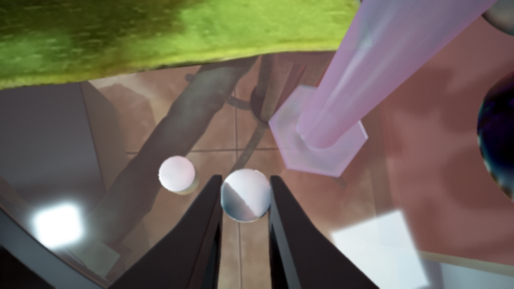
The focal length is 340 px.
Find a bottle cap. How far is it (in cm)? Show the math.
Location: (251, 201)
Opposite edges: (245, 168), (245, 222)
Size in the image = 222 - 168 = 54 px
Physical size ≈ 1.7 cm
Depth = focal length · physical size / size in the image = 340 · 1.7 / 54 = 10.7 cm
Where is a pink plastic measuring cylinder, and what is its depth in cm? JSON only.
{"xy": [315, 132], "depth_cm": 15.4}
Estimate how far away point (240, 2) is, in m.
0.196
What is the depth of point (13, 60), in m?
0.179
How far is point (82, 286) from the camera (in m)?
0.162
